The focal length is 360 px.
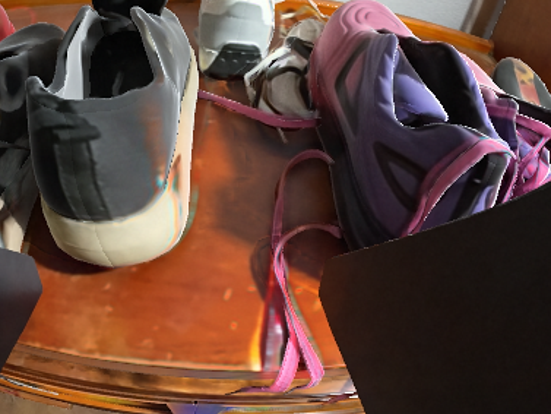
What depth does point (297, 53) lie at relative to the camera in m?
0.36

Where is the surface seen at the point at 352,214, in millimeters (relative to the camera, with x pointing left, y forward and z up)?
(-49, 226, -5)

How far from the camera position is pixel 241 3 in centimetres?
27.1

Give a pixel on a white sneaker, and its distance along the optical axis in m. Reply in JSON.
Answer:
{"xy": [231, 41], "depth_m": 0.291}

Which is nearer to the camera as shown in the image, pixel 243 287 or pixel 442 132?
pixel 442 132

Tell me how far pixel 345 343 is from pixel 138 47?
1.053 feet

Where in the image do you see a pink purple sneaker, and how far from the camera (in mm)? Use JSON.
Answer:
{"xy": [377, 130], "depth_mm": 209}

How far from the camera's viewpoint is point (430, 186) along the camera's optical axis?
7.01 inches

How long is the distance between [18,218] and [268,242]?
0.16 m

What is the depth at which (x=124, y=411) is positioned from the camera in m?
0.56

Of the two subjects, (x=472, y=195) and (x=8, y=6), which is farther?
(x=8, y=6)

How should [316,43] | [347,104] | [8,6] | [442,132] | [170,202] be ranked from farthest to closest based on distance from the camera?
[8,6] > [316,43] > [347,104] > [170,202] > [442,132]

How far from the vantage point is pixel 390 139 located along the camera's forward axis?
0.20 m

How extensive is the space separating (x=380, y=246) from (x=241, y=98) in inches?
11.04

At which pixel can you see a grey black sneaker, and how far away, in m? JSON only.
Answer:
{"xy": [114, 148], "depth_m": 0.142}

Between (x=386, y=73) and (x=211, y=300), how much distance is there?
6.83 inches

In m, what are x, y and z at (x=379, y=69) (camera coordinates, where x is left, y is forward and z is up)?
(-0.069, 0.211, 0.085)

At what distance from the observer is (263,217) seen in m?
0.24

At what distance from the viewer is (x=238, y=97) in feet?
1.04

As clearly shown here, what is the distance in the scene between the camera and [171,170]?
0.659 ft
